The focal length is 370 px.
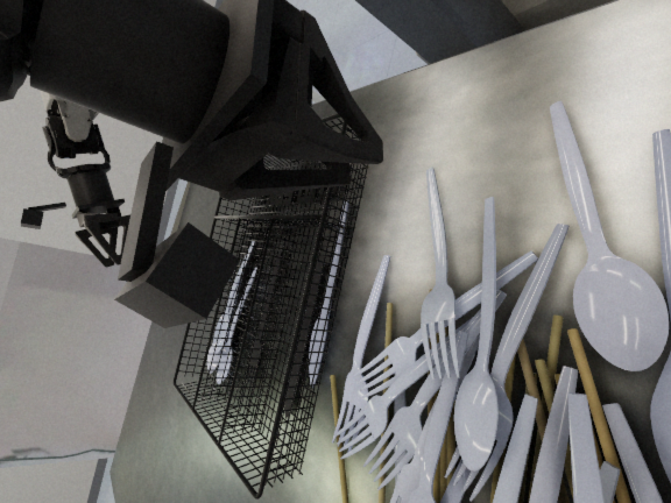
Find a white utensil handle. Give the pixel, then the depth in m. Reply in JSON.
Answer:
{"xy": [642, 494], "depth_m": 0.154}

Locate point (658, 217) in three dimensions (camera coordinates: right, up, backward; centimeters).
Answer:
(15.0, 1.6, -17.7)

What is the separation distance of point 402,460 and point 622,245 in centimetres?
18.2

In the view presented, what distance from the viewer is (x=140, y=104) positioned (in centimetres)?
13.6

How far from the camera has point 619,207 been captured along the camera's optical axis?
19.2cm

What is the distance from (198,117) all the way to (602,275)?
200 millimetres

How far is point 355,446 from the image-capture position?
29.0 centimetres

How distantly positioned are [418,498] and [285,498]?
167mm

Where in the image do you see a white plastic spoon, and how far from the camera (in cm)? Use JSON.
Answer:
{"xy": [620, 296], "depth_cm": 18.2}

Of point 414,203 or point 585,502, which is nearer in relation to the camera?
point 585,502

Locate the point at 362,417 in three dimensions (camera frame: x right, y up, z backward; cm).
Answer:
(2.0, -12.7, -28.8)

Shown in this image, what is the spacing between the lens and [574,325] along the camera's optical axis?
195 millimetres

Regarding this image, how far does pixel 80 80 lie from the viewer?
0.410 ft

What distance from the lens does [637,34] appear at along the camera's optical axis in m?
0.203

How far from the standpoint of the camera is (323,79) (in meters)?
0.184

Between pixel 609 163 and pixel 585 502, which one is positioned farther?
pixel 609 163

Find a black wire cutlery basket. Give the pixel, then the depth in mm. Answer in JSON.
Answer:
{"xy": [255, 355], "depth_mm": 428}

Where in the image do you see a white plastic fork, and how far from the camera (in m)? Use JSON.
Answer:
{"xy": [401, 358], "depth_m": 0.267}

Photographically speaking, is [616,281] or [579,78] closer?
[616,281]

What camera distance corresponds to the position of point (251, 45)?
4.75 inches

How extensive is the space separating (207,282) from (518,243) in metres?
0.185
